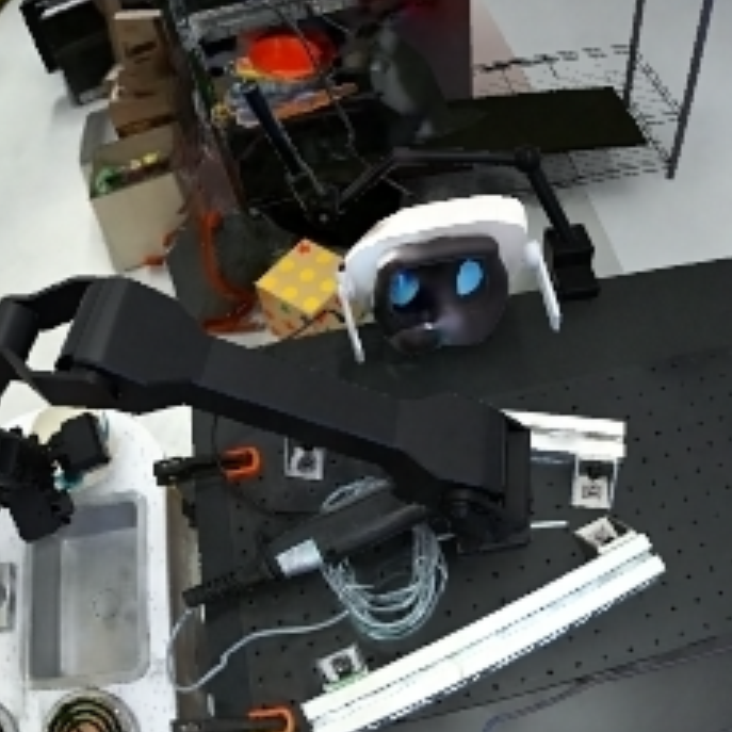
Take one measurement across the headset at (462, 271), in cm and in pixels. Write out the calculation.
Physical size ~ 19.4 cm
Endpoints: (339, 295), (542, 256)
Apparent size = sqrt((542 - 339)**2 + (295 - 256)**2) = 207 px
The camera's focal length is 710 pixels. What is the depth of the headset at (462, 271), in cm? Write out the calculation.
Distance from the camera = focal length * physical size / apparent size = 710 * 19.4 / 207 = 66.5 cm
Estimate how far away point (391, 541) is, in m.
0.660
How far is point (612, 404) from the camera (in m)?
0.715
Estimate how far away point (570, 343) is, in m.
0.770
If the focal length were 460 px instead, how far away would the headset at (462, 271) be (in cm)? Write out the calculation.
Distance from the camera = focal length * physical size / apparent size = 460 * 19.4 / 207 = 43.1 cm
